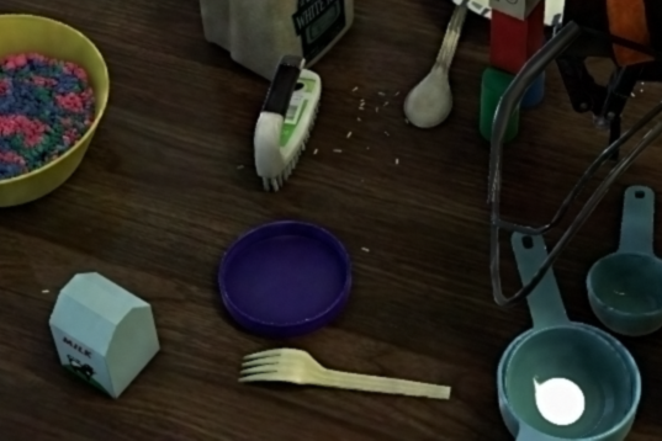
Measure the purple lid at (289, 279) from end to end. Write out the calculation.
Physical size ~ 9.6 cm
Opposite edges: (218, 279), (351, 279)
Size in pixels = 351 - 218 = 133 px
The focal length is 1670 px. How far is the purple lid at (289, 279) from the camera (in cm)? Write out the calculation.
Depth = focal length * physical size / size in pixels = 1670 * 9.6 / 133 = 120.5 cm
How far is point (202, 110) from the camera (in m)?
1.330
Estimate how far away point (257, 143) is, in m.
1.233
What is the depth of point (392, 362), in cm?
115.5
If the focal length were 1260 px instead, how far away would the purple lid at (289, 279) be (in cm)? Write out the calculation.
Depth = focal length * physical size / size in pixels = 1260 * 9.6 / 133 = 90.9 cm
